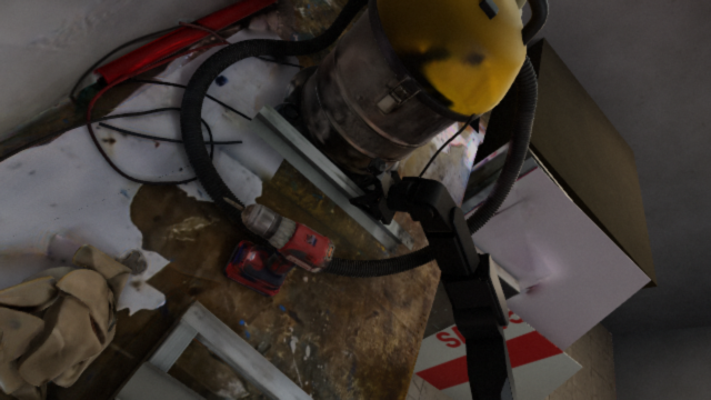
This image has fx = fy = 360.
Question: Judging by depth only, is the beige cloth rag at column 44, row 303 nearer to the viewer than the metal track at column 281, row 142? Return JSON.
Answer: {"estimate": true}

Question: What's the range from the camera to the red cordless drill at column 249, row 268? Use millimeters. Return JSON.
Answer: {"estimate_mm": 670}

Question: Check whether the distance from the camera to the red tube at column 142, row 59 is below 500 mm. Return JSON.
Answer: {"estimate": false}

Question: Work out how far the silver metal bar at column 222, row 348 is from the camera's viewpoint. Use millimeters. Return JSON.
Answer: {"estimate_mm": 605}

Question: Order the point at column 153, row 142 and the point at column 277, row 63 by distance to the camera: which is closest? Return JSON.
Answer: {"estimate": "point at column 153, row 142"}

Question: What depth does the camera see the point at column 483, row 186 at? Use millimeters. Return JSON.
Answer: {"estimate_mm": 1412}

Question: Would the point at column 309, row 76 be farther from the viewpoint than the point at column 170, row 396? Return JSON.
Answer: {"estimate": true}

